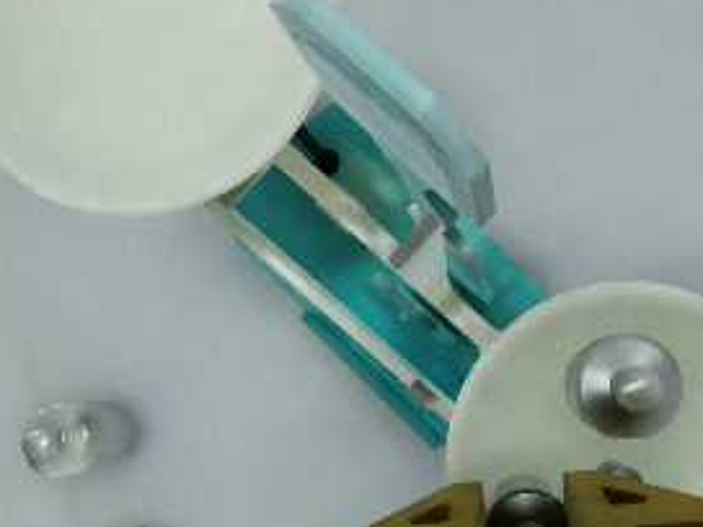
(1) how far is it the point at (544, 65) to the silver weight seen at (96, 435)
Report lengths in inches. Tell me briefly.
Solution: 7.6 inches or so.
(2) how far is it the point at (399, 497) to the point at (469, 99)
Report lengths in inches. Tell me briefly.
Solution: 5.5 inches or so.
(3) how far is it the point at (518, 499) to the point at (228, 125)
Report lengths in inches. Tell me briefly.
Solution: 3.4 inches or so.
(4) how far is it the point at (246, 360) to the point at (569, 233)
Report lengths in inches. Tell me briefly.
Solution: 4.8 inches or so.
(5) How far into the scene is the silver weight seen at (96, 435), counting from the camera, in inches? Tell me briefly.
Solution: Looks like 7.8 inches.
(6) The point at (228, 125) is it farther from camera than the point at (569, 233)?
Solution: No.
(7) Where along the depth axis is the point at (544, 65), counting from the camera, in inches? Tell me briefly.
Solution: Maybe 7.9 inches.
